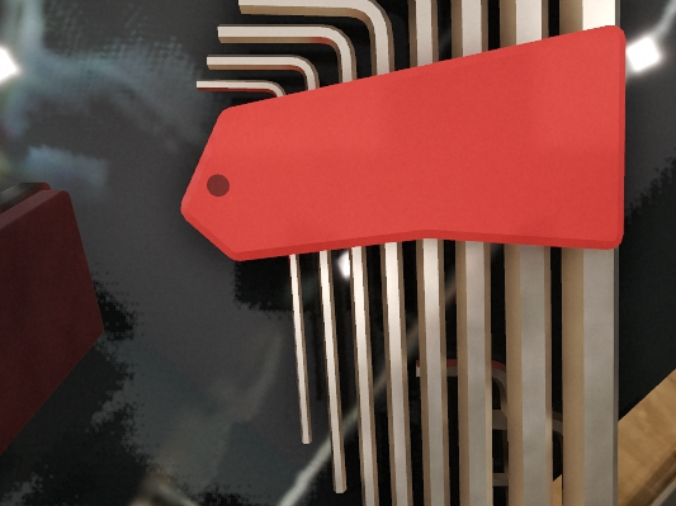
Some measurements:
[request] If the end effector should aim straight at pixel (486, 85), what in-plane move is needed? Use inches. Tell me briefly.
[reply] 0.7 in to the right and 0.6 in up.
[request] Tell me the end-effector-frame translation to pixel (383, 118). Use inches. Reply in plain English.
[reply] 0.1 in to the left, 0.4 in up and 1.7 in forward to reach pixel (383, 118).
[request] For the next grasp on pixel (570, 93), shift left or shift right? Answer in a sentence.
[reply] The answer is right.
[request] By how much should the gripper move forward to bring its tips level with pixel (570, 93)? Use inches. Answer in a sentence.
[reply] It's 1.7 in.
[request] Would the gripper still be short of pixel (486, 85) after advancing 4 in in the direction it points? Write 1 for yes and 0 for no.
[reply] 0
